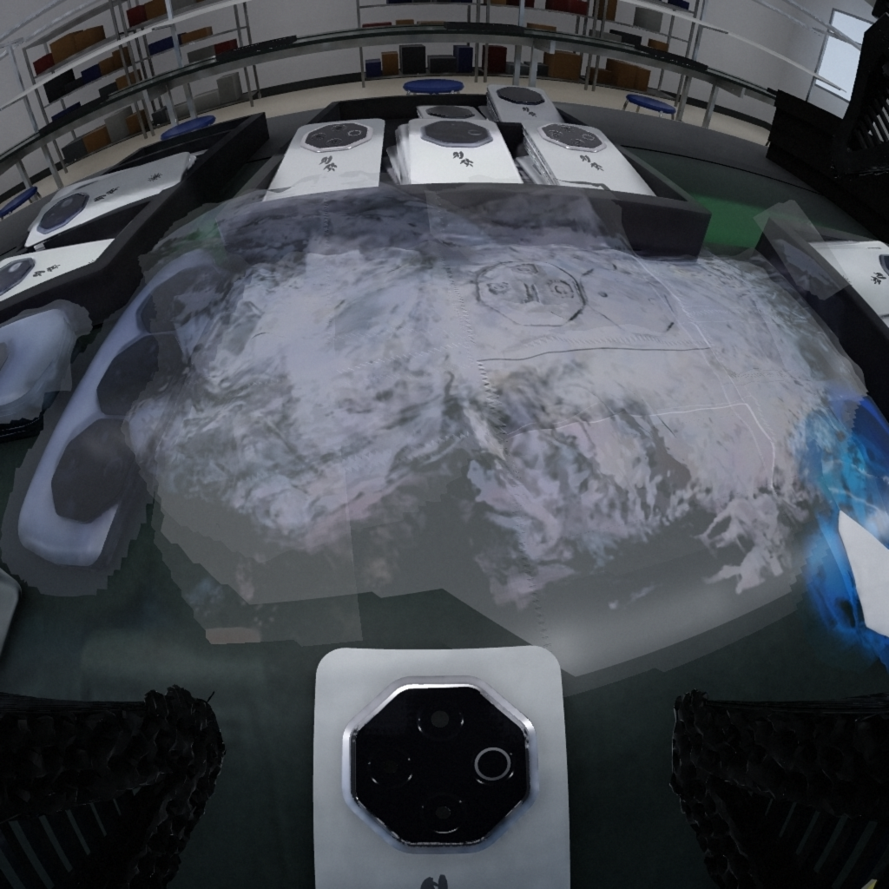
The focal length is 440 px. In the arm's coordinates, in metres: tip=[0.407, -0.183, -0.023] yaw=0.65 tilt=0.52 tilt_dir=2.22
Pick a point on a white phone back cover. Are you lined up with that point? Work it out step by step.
White phone back cover: pixel (355, 688)
Going straight down, the gripper lands at: (442, 736)
Gap right in the image ≈ -0.026 m
Gap up in the image ≈ 0.014 m
Image right, in the arm's axes = (cos(yaw), sin(yaw)) = (cos(0.65), sin(0.65)) = (0.796, 0.605)
Image up, in the arm's axes = (-sin(yaw), cos(yaw)) = (-0.605, 0.796)
Move = gap right * image right + gap up * image up = -0.026 * (0.796, 0.605) + 0.014 * (-0.605, 0.796) = (-0.029, -0.005) m
New position = tip + move = (0.407, -0.183) + (-0.029, -0.005) = (0.378, -0.188) m
Distance to move = sqrt((-0.029)^2 + (-0.005)^2) = 0.029 m
Lined up (within 0.02 m)? 0.029 >= 0.02, so no
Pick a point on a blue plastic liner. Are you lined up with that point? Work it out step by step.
Blue plastic liner: pixel (818, 594)
Going straight down, the gripper lands at: (442, 736)
Gap right in the image ≈ 0.151 m
Gap up in the image ≈ 0.031 m
Image right, in the arm's axes = (cos(yaw), sin(yaw)) = (cos(0.65), sin(0.65)) = (0.796, 0.605)
Image up, in the arm's axes = (-sin(yaw), cos(yaw)) = (-0.605, 0.796)
Move = gap right * image right + gap up * image up = 0.151 * (0.796, 0.605) + 0.031 * (-0.605, 0.796) = (0.101, 0.116) m
New position = tip + move = (0.407, -0.183) + (0.101, 0.116) = (0.508, -0.067) m
Distance to move = sqrt(0.101^2 + 0.116^2) = 0.154 m
Lined up (within 0.02 m)? 0.154 >= 0.02, so no
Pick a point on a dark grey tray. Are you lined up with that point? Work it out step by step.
Dark grey tray: pixel (682, 224)
Going straight down, the gripper lands at: (442, 736)
Gap right in the image ≈ 0.143 m
Gap up in the image ≈ 0.241 m
Image right, in the arm's axes = (cos(yaw), sin(yaw)) = (cos(0.65), sin(0.65)) = (0.796, 0.605)
Image up, in the arm's axes = (-sin(yaw), cos(yaw)) = (-0.605, 0.796)
Move = gap right * image right + gap up * image up = 0.143 * (0.796, 0.605) + 0.241 * (-0.605, 0.796) = (-0.032, 0.278) m
New position = tip + move = (0.407, -0.183) + (-0.032, 0.278) = (0.375, 0.095) m
Distance to move = sqrt((-0.032)^2 + 0.278^2) = 0.280 m
Lined up (within 0.02 m)? 0.280 >= 0.02, so no
